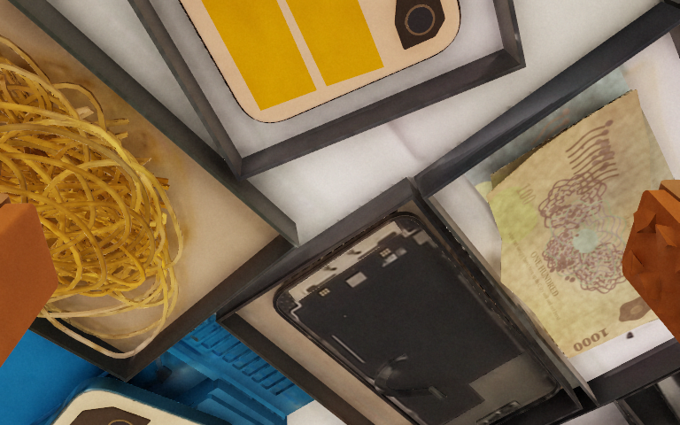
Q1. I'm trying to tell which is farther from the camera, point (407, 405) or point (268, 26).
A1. Point (407, 405).

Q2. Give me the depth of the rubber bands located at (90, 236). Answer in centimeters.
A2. 18.0 centimetres.

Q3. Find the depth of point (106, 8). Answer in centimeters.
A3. 16.6 centimetres.

